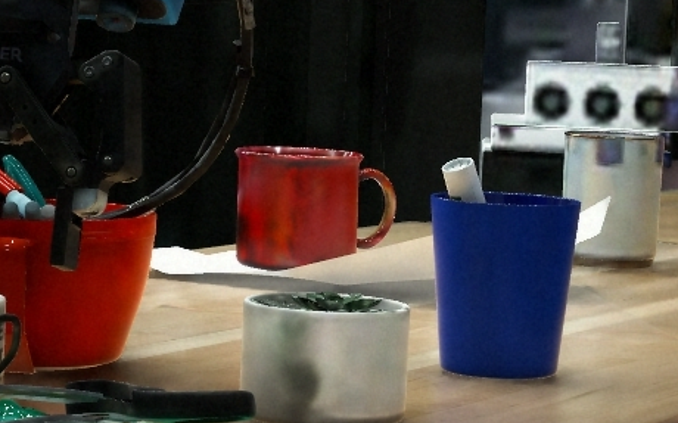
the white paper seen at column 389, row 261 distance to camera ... 2.2 m
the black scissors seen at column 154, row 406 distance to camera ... 1.3 m
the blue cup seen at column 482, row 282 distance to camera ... 1.8 m
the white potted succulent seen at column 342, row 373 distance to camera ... 1.6 m
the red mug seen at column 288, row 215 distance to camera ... 2.3 m
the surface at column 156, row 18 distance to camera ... 1.7 m
